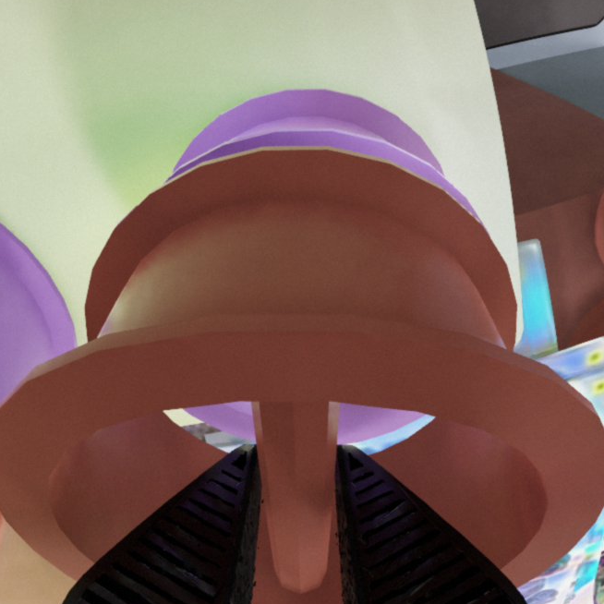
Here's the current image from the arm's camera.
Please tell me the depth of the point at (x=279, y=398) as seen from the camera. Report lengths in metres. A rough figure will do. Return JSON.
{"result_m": 0.05}
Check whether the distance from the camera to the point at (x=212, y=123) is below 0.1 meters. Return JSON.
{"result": false}
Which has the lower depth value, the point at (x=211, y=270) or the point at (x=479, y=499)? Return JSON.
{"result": "point at (x=211, y=270)"}
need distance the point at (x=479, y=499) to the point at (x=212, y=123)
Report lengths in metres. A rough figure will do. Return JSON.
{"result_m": 0.14}
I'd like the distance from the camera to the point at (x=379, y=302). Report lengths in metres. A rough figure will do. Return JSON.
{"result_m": 0.07}
